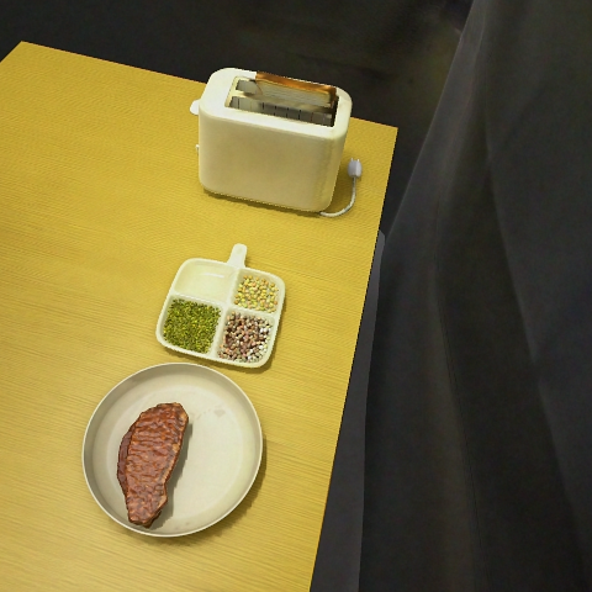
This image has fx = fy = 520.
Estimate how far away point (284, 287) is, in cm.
76.9
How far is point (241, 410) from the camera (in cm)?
67.0
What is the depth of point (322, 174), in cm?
79.9
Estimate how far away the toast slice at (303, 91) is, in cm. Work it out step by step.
True span ~ 11.9 cm
Edges: (256, 82), (335, 98)
Apparent span = sqrt((335 - 256)**2 + (98 - 82)**2) = 81 px
Distance = focal length * true span / apparent span = 520 * 11.9 / 81 = 76.4 cm
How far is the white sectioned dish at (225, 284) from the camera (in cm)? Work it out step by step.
True span ~ 16.4 cm
Edges: (170, 288), (279, 315)
Apparent span = sqrt((279 - 170)**2 + (315 - 288)**2) = 112 px
Distance = focal length * true span / apparent span = 520 * 16.4 / 112 = 76.1 cm
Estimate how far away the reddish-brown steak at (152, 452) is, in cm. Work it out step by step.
True span ~ 14.1 cm
Edges: (135, 524), (165, 403)
Apparent span = sqrt((165 - 135)**2 + (524 - 403)**2) = 125 px
Distance = focal length * true span / apparent span = 520 * 14.1 / 125 = 58.7 cm
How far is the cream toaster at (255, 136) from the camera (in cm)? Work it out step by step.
True span ~ 22.0 cm
Edges: (198, 125), (342, 153)
Apparent span = sqrt((342 - 198)**2 + (153 - 125)**2) = 147 px
Distance = focal length * true span / apparent span = 520 * 22.0 / 147 = 77.8 cm
